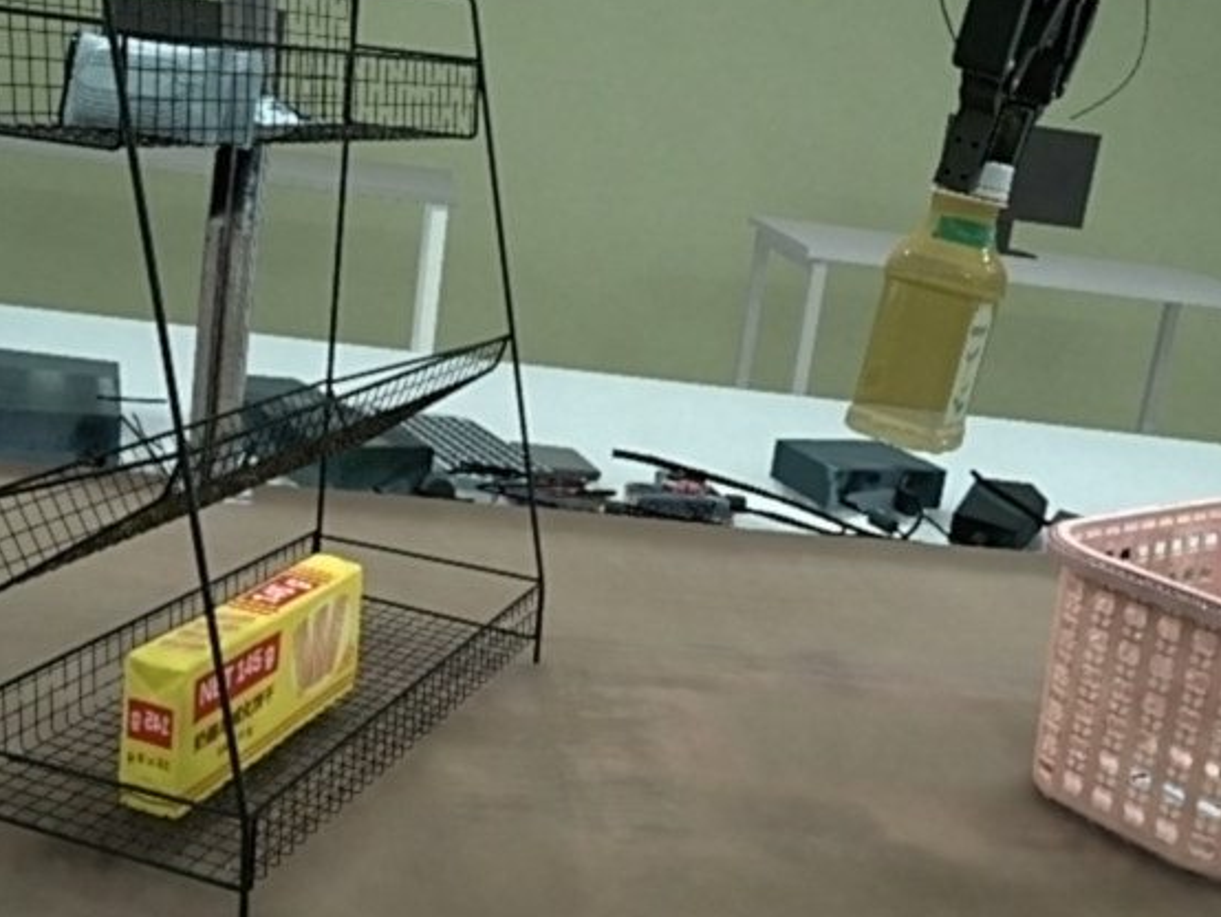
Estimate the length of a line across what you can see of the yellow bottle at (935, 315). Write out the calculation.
Physical span ≈ 6.7 cm
Endpoints: (879, 299), (991, 331)
Span in the image = sqrt((991 - 879)^2 + (331 - 299)^2) = 116 px
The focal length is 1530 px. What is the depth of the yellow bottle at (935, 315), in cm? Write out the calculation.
Depth = focal length * physical span / span in the image = 1530 * 6.7 / 116 = 88.4 cm
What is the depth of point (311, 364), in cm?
197.0
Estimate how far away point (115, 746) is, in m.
0.877
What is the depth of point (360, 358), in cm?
205.3
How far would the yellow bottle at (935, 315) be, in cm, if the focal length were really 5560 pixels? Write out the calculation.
Depth = focal length * physical span / span in the image = 5560 * 6.7 / 116 = 321.1 cm
